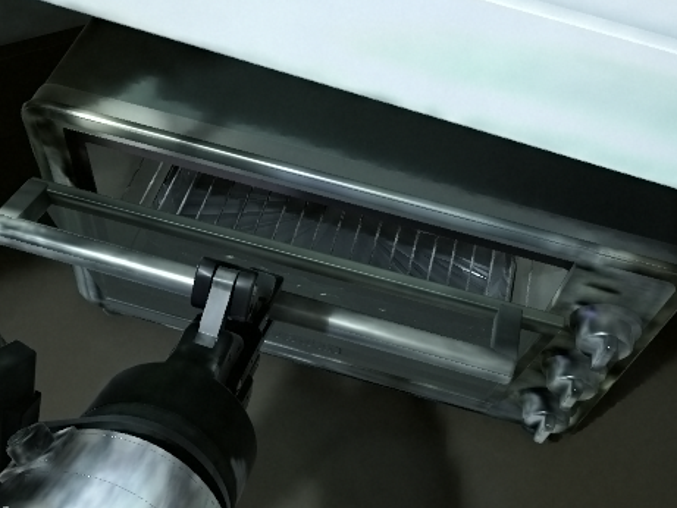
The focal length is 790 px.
(1) Give me the range from the camera to the toaster oven located at x=554, y=316.
Solution: ~0.466 m
(2) Could you estimate how far pixel x=219, y=190 is from the camera?
Solution: ~0.698 m
(3) Which of these is closer to the viewer: pixel x=292, y=444 or pixel x=588, y=6?
Solution: Pixel x=588, y=6
(4) I want to know how far pixel x=583, y=143 is from the camera.
Solution: ~0.283 m
(5) Please tell me the depth of pixel x=464, y=218 as seen from the camera.
Solution: ~0.481 m
